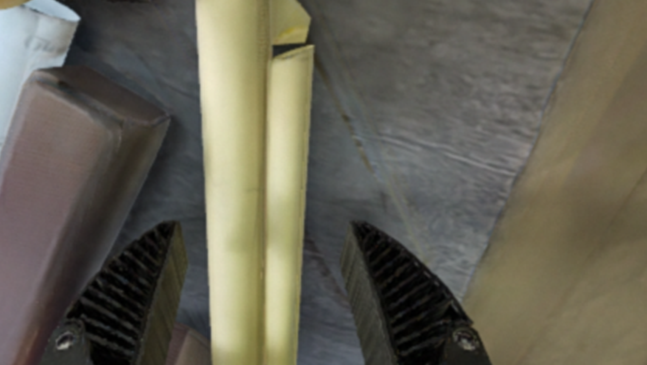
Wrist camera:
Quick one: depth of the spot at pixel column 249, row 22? 124 mm
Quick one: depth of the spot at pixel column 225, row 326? 167 mm
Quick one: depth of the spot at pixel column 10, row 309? 134 mm
